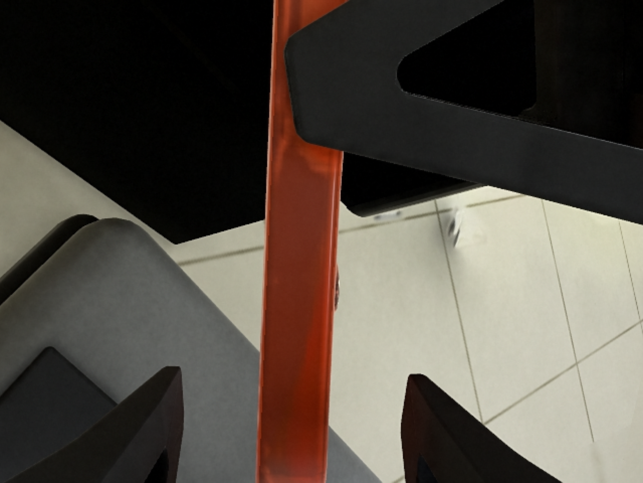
Where along the depth axis is point (112, 129), counting from the camera? A rough figure will do. Reply in plain English. -> The distance from the camera to point (112, 129) comes out to 57 cm.
So how far is point (507, 18) from point (243, 361)? A rough figure will do. Reply in plain English. -> Going straight from point (507, 18) to point (243, 361) covers 39 cm.
I need to know if point (313, 269) is closer than 20 cm to the camera. Yes or no? -> Yes.
